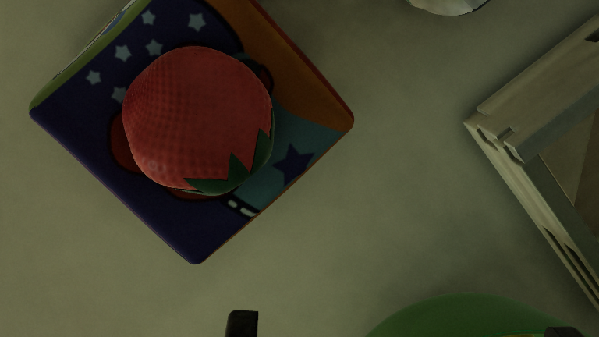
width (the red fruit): 0.043 m
